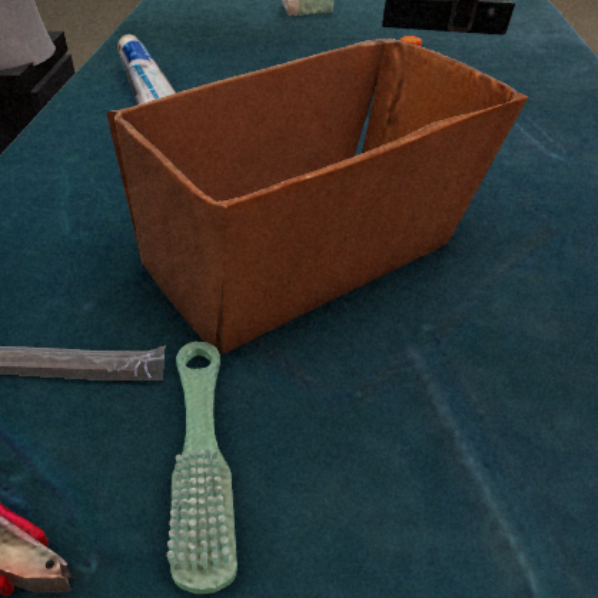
What's the extra depth of the point at 359,2 beyond the cardboard box at 223,239?

27.3 inches.

Which is further into the scene, the black stapler at 417,16 or the point at 75,385?

The black stapler at 417,16.

Could you check if the light green brush at 202,564 is closer to the camera than 20 inches?

Yes.

From the camera, how far is the point at 545,398?

14.6 inches.

Would you say the point at 508,178 or the point at 179,268 is farther from the camera?

The point at 508,178.

Please determine how far apart the black stapler at 417,16 and the cardboard box at 223,239 are.

16.2 inches.

